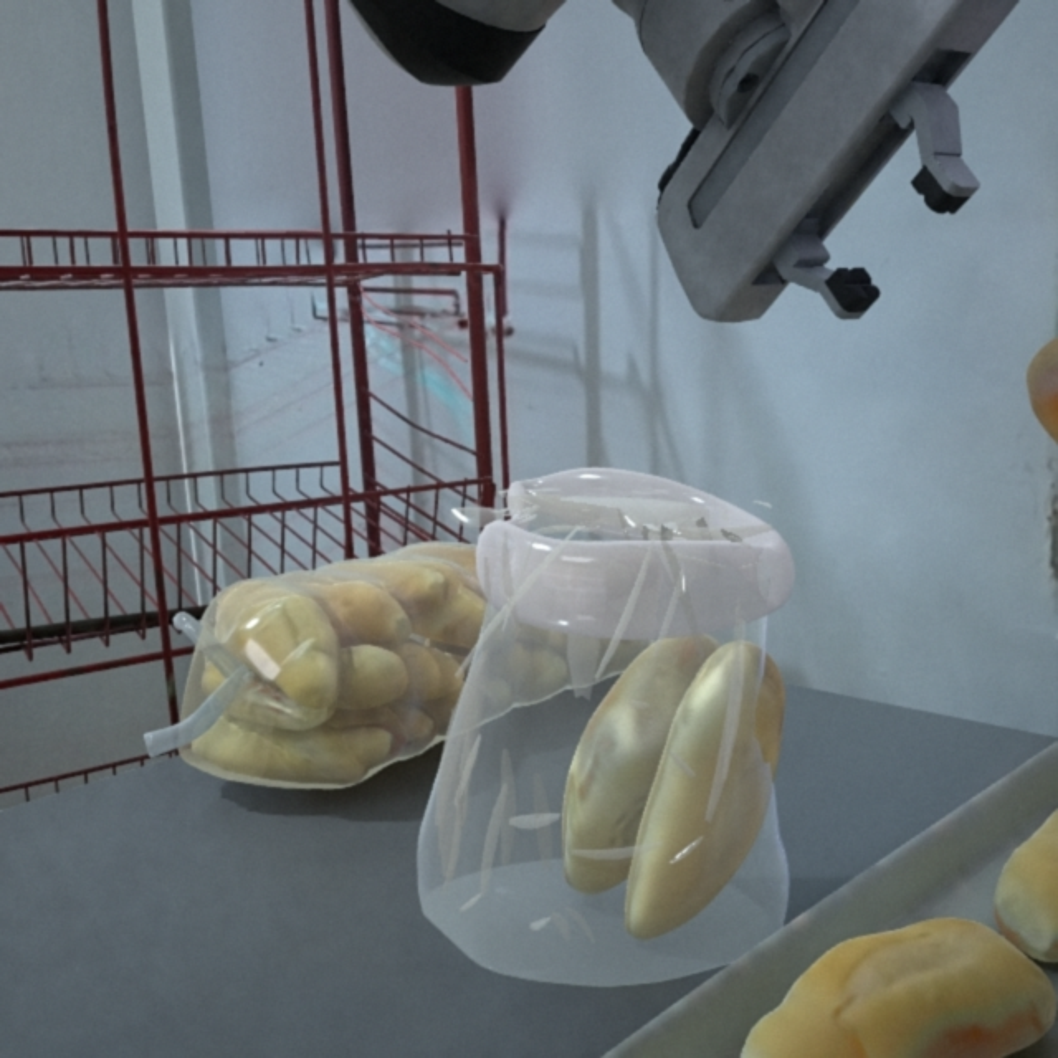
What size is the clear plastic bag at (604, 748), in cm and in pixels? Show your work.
Physical size ≈ 24.4 cm
Endpoints: (601, 986), (609, 468)
Size in pixels = √((609 − 601)² + (986 − 468)²) = 518 px
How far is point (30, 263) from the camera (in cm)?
86.9
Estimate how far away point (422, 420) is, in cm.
138.2
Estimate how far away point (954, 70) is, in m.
0.47
